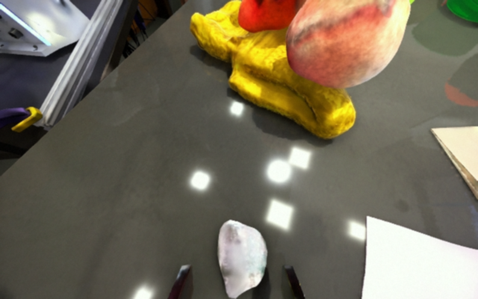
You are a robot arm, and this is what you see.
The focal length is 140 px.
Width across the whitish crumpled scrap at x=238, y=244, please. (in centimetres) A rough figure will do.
4 cm
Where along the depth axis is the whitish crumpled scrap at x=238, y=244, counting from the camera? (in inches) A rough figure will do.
5 in
